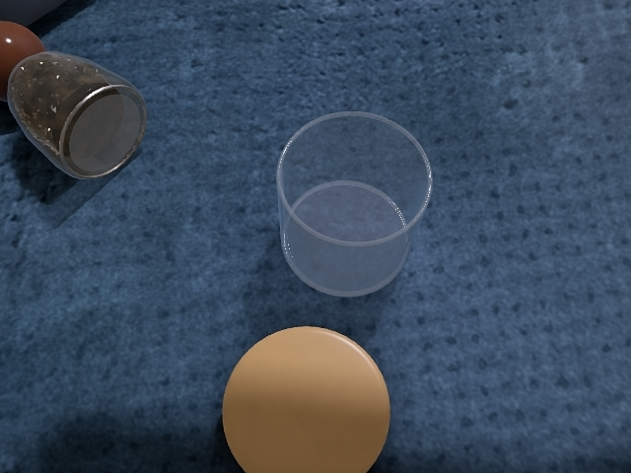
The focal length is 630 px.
> Camera distance of the clear container located at (332,170)? Use a full sentence.
The image puts the clear container located at (332,170) at a depth of 178 mm.
> Of the two, point (10,0) and point (249,390), which is closest to the camera? Use a full sentence.
Measured from the camera, the closer of point (10,0) and point (249,390) is point (249,390).
> Find the distance between the tan round lid located at (268,402) and the camera. Use a full sentence.
The distance between the lens and the tan round lid located at (268,402) is 144 mm.
> Tell me the distance from the viewpoint to the speckled glass container located at (68,92). Use a full sentence.
Relative to the camera, the speckled glass container located at (68,92) sits at a depth of 161 mm.
